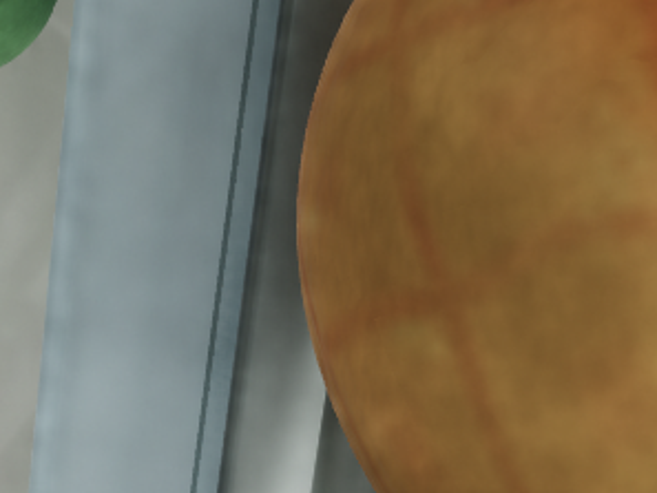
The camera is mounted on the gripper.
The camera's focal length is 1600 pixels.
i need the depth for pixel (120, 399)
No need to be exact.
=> About 18 cm.
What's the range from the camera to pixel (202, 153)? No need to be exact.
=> About 17 cm.
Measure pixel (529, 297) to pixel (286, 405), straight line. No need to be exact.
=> About 7 cm.
